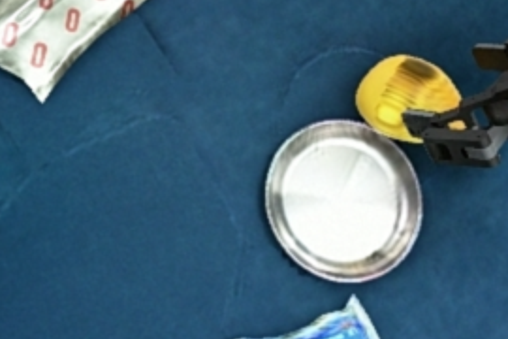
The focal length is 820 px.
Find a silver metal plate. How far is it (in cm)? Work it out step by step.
Pixel: (332, 232)
Endpoints: (285, 141), (402, 258)
Size in pixels = sqrt((402 - 285)^2 + (258 - 141)^2) = 165 px
Physical size: about 14.2 cm
Depth = focal length * physical size / size in pixels = 820 * 14.2 / 165 = 70.6 cm
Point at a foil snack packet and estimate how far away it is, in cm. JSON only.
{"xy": [78, 2], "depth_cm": 68.7}
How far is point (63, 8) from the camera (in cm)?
68.0
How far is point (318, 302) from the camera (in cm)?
67.8
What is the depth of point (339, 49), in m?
0.764
